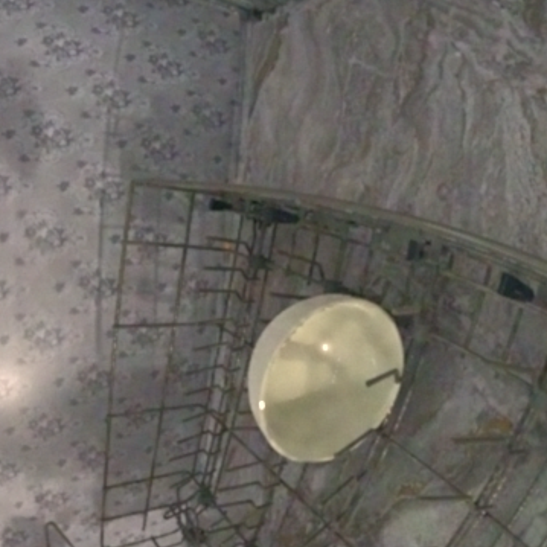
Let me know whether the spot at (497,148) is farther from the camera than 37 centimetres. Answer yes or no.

No.

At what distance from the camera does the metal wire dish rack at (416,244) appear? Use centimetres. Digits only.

20.1

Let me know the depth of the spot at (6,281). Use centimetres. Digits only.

36.7

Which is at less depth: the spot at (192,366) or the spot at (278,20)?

spot at (278,20)

